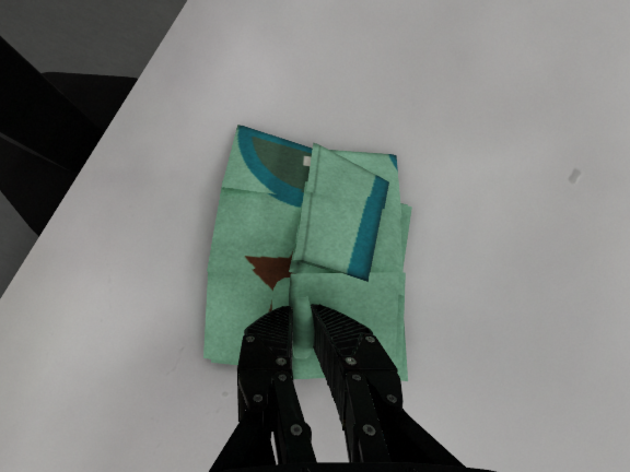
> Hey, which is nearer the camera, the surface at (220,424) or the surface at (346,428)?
The surface at (346,428).
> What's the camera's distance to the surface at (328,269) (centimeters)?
18.9 cm.
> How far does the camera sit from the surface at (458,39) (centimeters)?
32.2 cm.
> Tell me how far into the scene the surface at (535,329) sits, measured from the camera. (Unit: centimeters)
28.7 cm.
